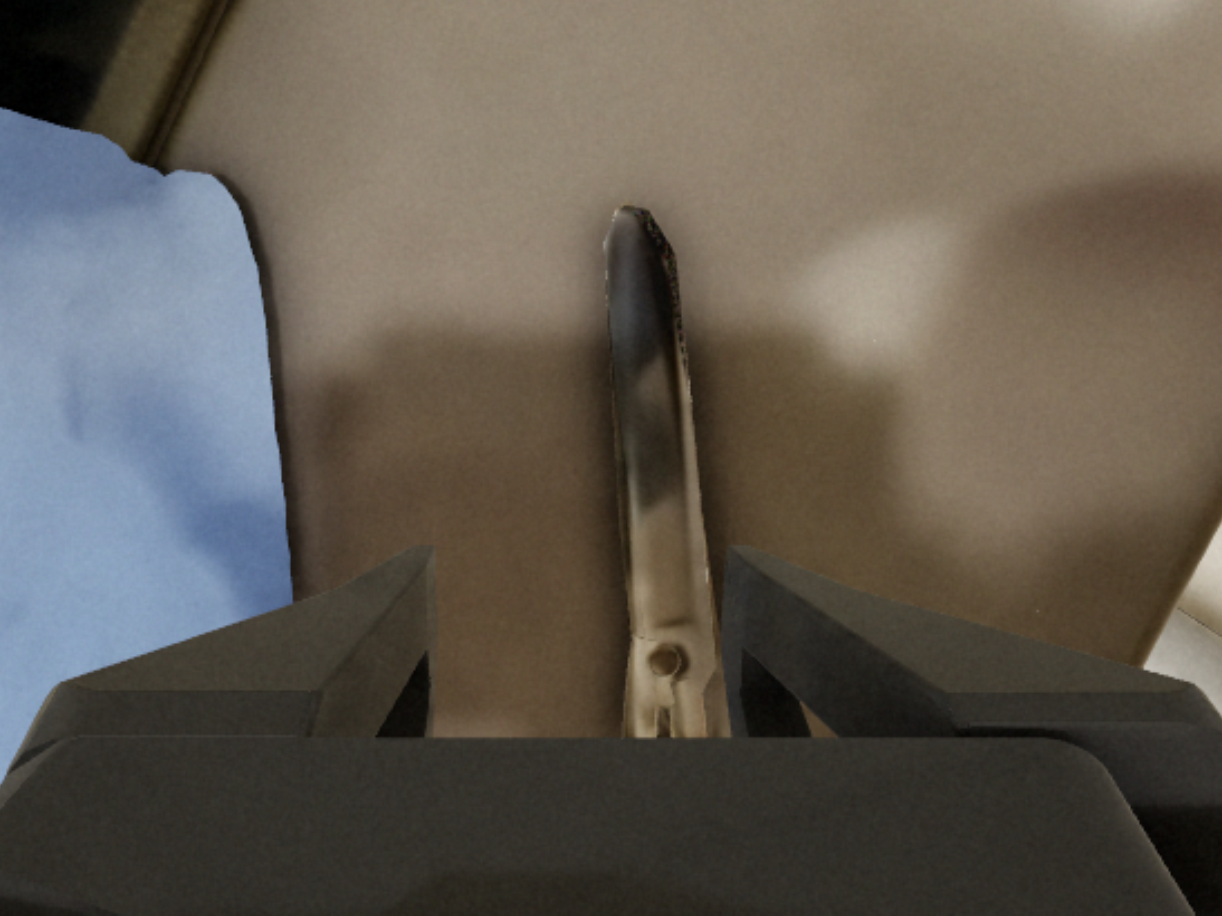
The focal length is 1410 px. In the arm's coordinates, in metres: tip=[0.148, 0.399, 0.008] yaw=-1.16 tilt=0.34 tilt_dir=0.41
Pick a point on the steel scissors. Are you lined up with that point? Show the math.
Steel scissors: pixel (646, 287)
Spot straight below the gripper: (556, 487)
Gap right in the image ≈ 0.016 m
Gap up in the image ≈ 0.038 m
Image right, in the arm's axes = (cos(yaw), sin(yaw)) = (cos(-1.16), sin(-1.16)) = (0.399, -0.917)
Image up, in the arm's axes = (-sin(yaw), cos(yaw)) = (0.917, 0.399)
Move = gap right · image right + gap up · image up = 0.016 · (0.399, -0.917) + 0.038 · (0.917, 0.399) = (0.041, 0.000) m
New position = tip + move = (0.148, 0.399) + (0.041, 0.000) = (0.189, 0.399) m
Length of the move = √(0.041² + 0.000²) = 0.041 m
Lined up (within 0.02 m)? 0.041 ≥ 0.02, so no
